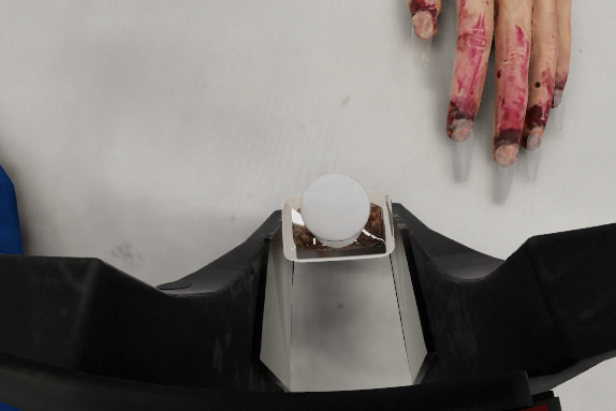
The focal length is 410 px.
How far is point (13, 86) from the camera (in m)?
0.18
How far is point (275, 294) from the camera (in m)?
0.11
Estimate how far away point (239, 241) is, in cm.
17.4
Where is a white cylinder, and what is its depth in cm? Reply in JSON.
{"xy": [349, 206], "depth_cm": 8.9}
